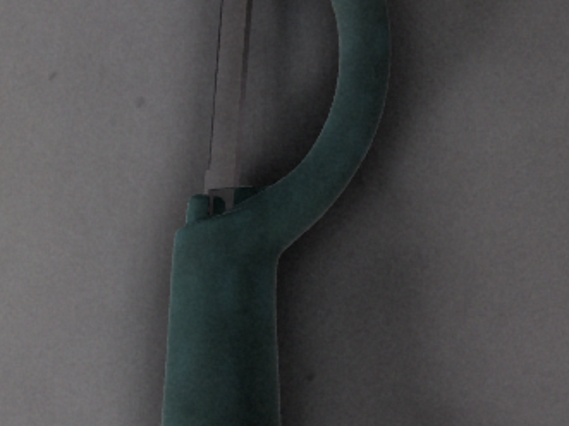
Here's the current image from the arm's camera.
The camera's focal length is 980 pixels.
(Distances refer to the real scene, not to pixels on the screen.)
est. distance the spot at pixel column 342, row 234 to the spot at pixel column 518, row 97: 3.9 centimetres
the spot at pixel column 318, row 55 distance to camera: 18.0 centimetres
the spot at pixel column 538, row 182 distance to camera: 17.6 centimetres
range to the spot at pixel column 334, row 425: 16.9 centimetres
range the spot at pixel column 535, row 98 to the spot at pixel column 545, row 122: 0.5 centimetres
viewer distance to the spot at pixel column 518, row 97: 17.9 centimetres
